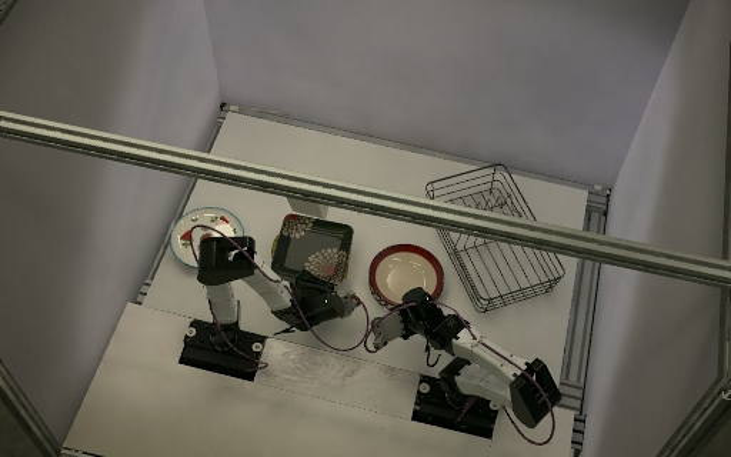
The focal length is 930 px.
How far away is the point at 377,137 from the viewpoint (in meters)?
2.841

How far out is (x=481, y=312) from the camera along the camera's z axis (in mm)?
2456

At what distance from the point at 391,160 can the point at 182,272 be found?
27.57 inches

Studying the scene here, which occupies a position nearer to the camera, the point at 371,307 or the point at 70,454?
the point at 70,454

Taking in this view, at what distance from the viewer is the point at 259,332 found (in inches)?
95.44

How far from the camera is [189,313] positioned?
2449 mm

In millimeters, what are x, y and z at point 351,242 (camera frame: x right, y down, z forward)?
(-37, 37, 2537)

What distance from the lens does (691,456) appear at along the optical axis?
4.680ft

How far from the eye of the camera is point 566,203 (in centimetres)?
269.4

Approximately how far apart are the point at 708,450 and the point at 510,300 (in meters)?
1.129

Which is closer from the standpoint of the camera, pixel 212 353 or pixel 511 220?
pixel 511 220

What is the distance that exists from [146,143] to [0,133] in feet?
0.763

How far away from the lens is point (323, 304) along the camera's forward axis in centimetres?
223.1

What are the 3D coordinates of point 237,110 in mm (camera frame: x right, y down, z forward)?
(-394, -363, 2872)

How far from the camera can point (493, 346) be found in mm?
2038

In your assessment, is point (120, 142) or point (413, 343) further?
point (413, 343)

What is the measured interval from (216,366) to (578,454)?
0.928 meters

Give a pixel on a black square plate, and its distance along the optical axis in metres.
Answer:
(326, 240), 2.510 metres
